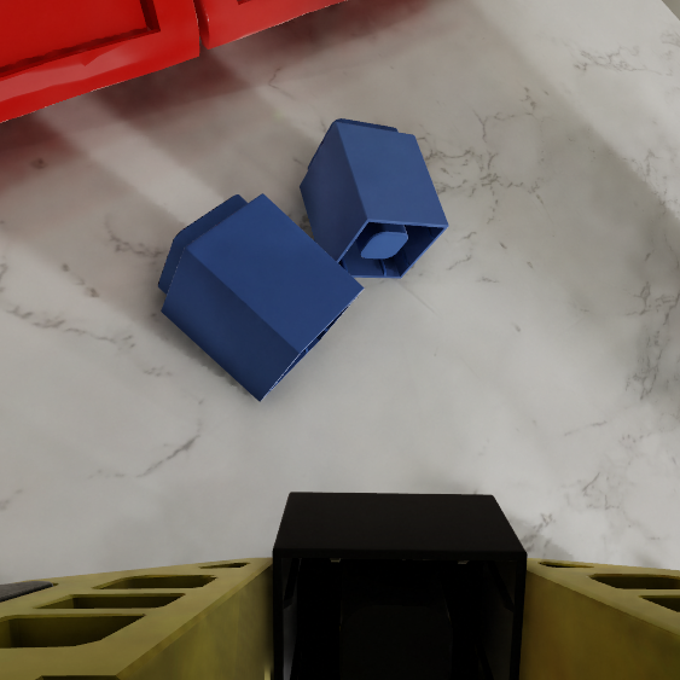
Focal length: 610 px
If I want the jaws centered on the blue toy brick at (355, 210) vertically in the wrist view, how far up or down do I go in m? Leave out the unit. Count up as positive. 0.066
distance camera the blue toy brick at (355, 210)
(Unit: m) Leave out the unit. 0.186
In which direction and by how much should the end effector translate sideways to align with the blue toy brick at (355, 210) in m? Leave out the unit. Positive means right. -0.005
